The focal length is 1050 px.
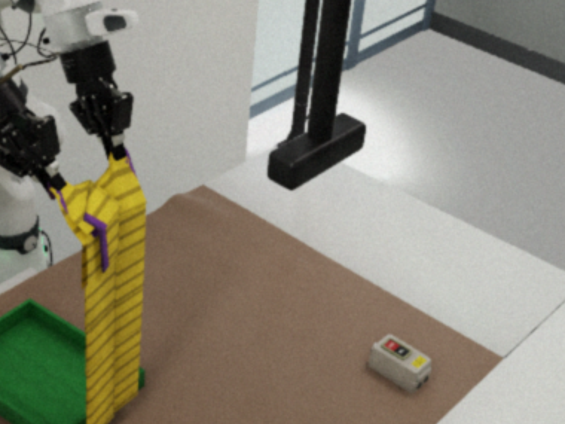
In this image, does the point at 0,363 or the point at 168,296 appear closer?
the point at 0,363

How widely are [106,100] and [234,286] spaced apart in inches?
28.18

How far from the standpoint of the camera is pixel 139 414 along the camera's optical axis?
1835 mm

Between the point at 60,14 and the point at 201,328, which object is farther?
the point at 201,328

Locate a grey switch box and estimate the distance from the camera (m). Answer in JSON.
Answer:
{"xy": [402, 369], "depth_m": 1.930}

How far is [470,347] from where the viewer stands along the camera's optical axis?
2.056 m

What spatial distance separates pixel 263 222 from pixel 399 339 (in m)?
0.484

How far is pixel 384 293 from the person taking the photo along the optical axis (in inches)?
85.23

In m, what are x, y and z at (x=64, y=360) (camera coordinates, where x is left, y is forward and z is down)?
(0.397, 1.917, 0.271)

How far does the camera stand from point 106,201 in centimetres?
153.5

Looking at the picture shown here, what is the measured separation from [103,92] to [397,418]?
80.1cm

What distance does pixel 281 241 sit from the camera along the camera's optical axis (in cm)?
227.6

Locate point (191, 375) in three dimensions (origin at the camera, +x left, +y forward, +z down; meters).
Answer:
(0.167, 1.923, 0.298)

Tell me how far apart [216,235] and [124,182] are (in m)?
0.709

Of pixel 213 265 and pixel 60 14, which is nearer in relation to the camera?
pixel 60 14

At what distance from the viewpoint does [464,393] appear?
76.84 inches

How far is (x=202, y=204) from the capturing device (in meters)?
2.347

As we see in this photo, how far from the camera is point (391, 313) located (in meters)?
2.118
